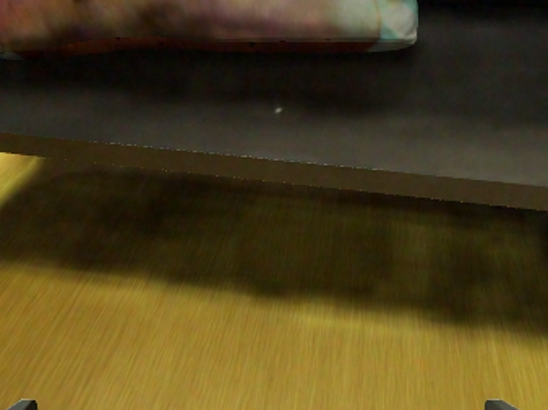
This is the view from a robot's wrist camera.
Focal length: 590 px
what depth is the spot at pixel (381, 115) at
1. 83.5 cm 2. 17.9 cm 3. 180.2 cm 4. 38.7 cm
4
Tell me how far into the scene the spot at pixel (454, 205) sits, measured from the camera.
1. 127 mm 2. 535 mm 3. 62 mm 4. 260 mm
2
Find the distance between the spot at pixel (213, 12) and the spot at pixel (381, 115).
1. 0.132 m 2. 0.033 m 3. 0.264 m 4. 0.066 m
1
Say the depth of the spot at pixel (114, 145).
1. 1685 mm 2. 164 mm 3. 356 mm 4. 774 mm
3
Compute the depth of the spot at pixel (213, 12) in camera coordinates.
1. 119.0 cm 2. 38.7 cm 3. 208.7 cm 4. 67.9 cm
2
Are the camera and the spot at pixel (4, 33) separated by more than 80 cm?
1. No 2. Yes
1
